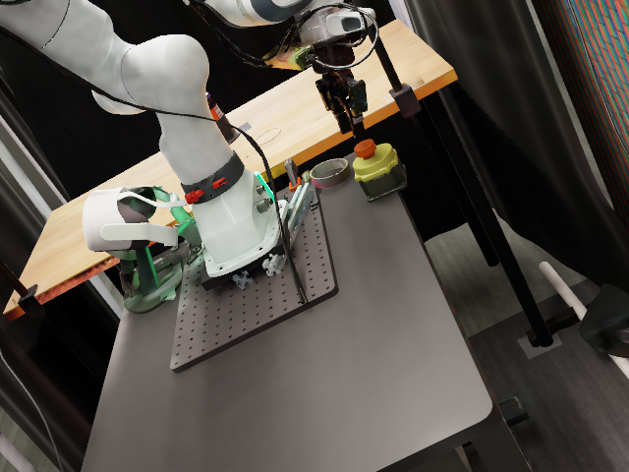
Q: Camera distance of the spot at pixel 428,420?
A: 0.91 metres
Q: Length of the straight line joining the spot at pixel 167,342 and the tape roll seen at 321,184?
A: 0.44 metres
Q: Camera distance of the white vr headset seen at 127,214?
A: 1.45 metres
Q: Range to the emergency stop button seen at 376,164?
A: 1.40 metres
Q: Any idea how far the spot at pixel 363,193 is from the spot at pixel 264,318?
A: 0.35 metres
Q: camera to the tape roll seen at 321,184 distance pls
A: 1.56 metres
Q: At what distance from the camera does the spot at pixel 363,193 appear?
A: 1.48 metres
